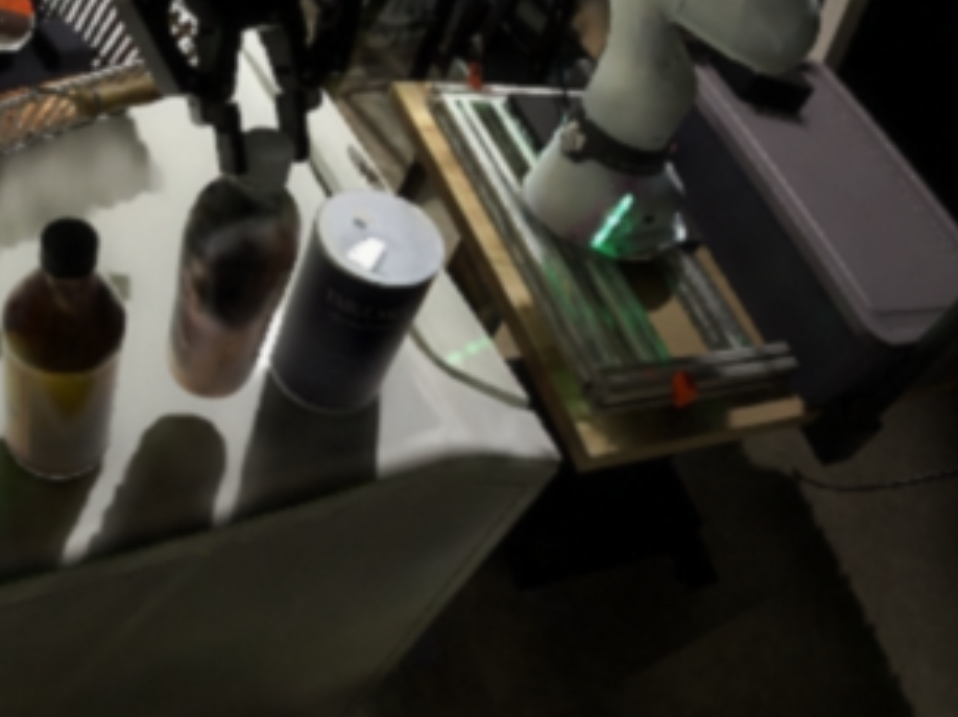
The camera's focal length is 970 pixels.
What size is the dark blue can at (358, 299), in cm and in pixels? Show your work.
Actual size ≈ 15.8 cm
Opposite edges: (320, 412), (394, 195)
Size in the image = √((394 − 320)² + (412 − 195)²) = 229 px
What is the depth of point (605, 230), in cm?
107.9
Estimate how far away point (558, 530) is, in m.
1.602
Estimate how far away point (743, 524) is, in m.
1.991
